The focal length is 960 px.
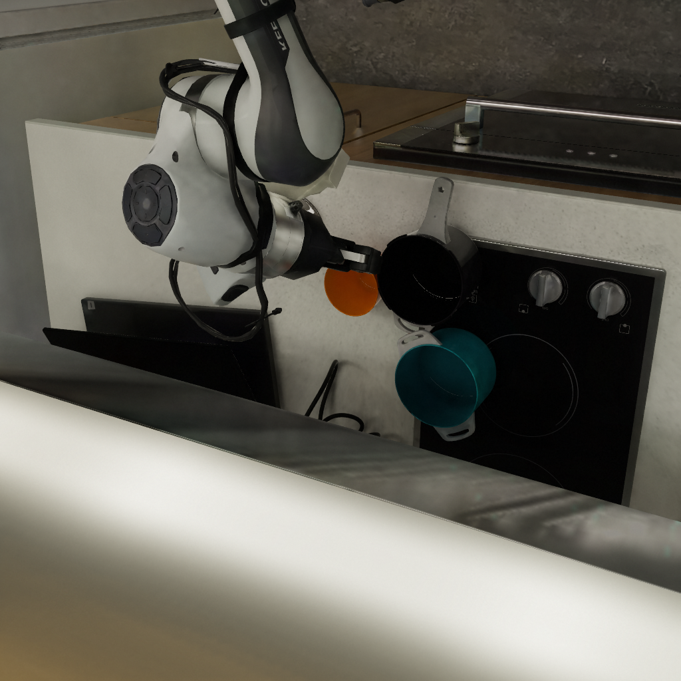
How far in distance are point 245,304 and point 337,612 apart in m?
0.863

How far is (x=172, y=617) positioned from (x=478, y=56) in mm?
1638

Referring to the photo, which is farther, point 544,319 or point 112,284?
point 112,284

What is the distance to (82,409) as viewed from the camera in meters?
0.700

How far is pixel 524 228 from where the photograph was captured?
1158 millimetres

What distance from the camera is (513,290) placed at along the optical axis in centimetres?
118.7

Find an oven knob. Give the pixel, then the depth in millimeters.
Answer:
(467,136), 1350 millimeters

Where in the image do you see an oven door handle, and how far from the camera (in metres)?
(619, 122), 1.348 metres

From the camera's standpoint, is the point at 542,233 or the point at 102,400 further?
the point at 542,233

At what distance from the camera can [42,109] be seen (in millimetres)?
1618

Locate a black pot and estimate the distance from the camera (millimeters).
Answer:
(431, 264), 1229 millimeters

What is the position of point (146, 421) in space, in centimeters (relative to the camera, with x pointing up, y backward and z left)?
(-5.7, -67.9, 13.8)

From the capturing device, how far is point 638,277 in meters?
1.106

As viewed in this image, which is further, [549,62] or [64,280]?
[549,62]

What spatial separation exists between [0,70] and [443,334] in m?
0.856

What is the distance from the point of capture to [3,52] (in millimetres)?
1528

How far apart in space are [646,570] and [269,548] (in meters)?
0.231

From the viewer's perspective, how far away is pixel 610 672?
0.518 m

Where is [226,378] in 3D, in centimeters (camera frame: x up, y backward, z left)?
(-5.4, -136.3, 16.2)

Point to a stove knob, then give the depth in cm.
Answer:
[608,300], 111.5 cm

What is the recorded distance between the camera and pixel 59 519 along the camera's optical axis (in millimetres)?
683
